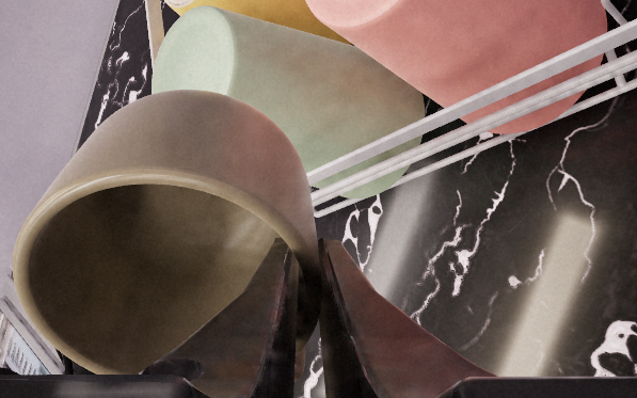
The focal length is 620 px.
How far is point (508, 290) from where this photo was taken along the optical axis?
0.327 meters

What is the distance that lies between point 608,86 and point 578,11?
0.060 m

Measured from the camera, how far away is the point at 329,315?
0.389 feet

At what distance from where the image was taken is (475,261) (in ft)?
1.117

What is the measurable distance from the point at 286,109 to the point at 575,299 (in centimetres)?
17.0

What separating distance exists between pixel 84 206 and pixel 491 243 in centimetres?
23.7

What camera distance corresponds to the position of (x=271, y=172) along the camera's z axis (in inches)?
5.20

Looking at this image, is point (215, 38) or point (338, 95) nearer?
point (215, 38)

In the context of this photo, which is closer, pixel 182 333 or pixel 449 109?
pixel 182 333

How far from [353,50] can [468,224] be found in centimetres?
11.6

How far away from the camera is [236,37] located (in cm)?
25.8

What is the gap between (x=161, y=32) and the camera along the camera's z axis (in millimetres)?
366

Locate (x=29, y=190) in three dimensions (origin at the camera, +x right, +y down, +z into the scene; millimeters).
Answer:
(-324, -10, 686)

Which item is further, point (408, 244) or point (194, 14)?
point (408, 244)

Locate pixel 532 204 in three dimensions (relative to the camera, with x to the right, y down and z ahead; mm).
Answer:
(113, 3, 323)

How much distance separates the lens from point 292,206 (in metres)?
0.130

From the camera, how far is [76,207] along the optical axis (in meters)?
0.152
